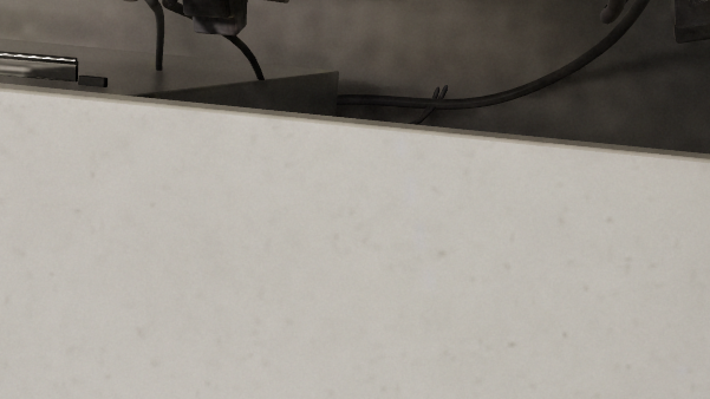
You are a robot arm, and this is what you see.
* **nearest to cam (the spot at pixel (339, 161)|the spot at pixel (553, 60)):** the spot at pixel (339, 161)
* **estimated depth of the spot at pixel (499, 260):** 54 centimeters
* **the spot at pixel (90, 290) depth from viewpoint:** 58 centimeters
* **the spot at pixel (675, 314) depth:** 53 centimeters
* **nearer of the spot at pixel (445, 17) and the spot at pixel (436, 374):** the spot at pixel (436, 374)
